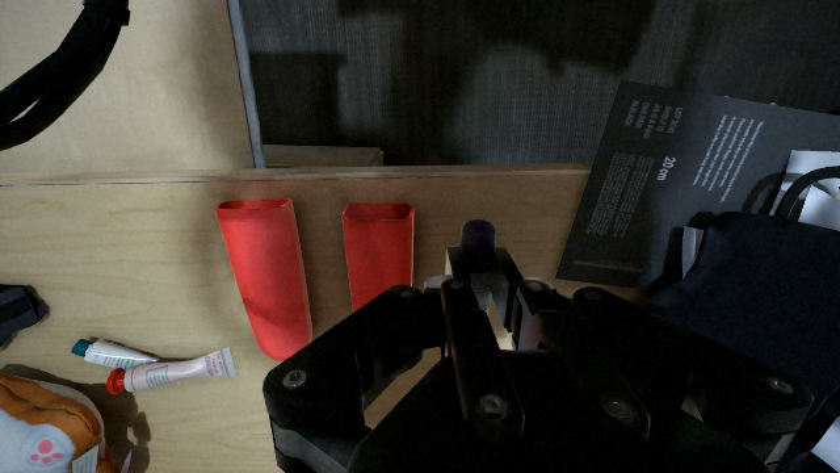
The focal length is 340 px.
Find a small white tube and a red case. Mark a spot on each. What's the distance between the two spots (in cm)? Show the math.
Small white tube: at (92, 355), depth ≈ 24.2 cm
Red case: at (243, 225), depth ≈ 20.1 cm
Difference across the image ≈ 15.7 cm
Depth difference = 24.2 - 20.1 = 4.1 cm
Straight-line distance = √(difference across the image² + depth difference²) = √(15.7² + 4.1²) = 16.2 cm
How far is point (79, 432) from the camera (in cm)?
22.9
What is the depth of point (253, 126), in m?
0.266
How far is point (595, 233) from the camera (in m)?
0.222
